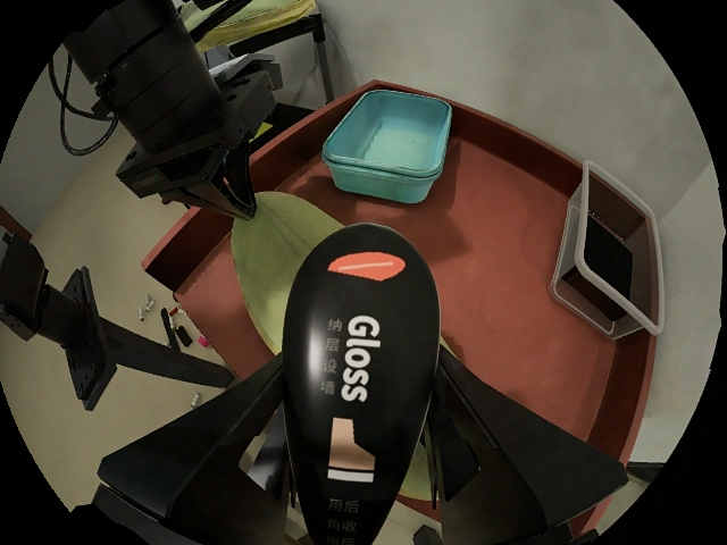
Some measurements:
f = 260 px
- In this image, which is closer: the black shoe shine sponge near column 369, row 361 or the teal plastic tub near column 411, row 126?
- the black shoe shine sponge
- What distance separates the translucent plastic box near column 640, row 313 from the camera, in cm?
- 12.1 cm
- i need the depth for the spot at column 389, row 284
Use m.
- 0.080 m
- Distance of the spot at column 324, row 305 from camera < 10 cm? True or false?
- true
